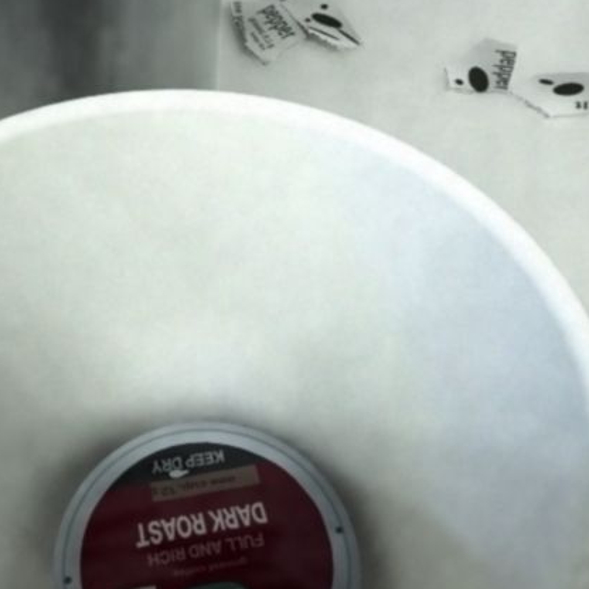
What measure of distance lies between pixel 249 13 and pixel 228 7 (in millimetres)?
12

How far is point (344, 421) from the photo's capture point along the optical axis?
0.140 metres

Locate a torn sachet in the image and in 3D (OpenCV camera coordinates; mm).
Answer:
(265, 36), at (-11, -99, 315)

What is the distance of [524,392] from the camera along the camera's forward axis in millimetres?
98

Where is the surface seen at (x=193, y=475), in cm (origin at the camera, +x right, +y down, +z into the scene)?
(-1.8, 3.1, 14.4)

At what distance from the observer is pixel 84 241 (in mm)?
121

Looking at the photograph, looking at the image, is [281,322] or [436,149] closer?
[281,322]

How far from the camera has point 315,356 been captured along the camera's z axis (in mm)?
136

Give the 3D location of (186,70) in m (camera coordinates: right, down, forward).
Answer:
(-0.022, -0.047, 0.169)

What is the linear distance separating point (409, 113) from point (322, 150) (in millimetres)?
197

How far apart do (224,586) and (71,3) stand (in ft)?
0.333

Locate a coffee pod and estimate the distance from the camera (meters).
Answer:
[221, 555], 0.135 meters

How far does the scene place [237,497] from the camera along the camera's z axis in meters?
0.142

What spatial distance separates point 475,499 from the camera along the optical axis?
10.9 cm

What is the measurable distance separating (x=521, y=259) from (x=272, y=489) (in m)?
0.067

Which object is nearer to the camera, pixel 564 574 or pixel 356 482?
pixel 564 574

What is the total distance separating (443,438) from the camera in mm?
118

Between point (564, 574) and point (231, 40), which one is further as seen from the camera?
point (231, 40)

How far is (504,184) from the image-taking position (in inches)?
11.10
